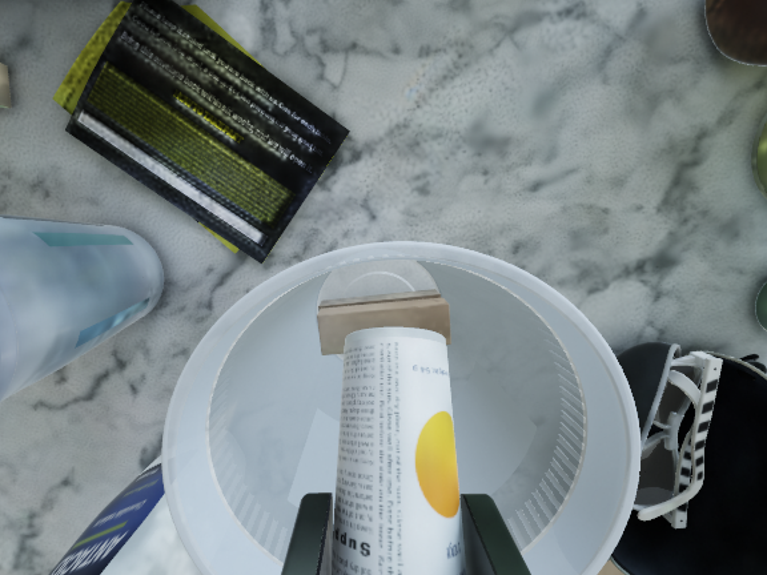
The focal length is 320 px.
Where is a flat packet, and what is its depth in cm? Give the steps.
Location: (151, 116)
Edges: (101, 53), (307, 194)
Size in pixels = √((307 − 101)² + (194 − 53)²) = 250 px
True size ≈ 14.3 cm
Depth = focal length × true size / size in pixels = 320 × 14.3 / 250 = 18.3 cm
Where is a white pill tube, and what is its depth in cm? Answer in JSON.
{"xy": [412, 561], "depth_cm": 5.7}
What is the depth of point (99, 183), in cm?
20.1
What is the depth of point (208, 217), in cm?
20.0
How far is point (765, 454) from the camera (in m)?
0.194
